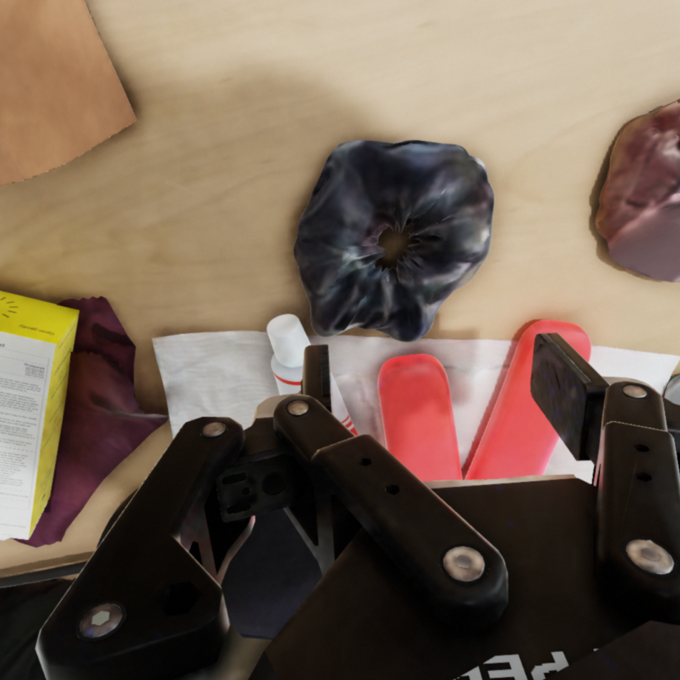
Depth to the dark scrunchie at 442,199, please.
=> 8.9 inches
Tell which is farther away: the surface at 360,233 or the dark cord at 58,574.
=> the dark cord at 58,574
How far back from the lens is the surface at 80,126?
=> 7.5 inches
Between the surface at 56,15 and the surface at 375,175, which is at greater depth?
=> the surface at 375,175
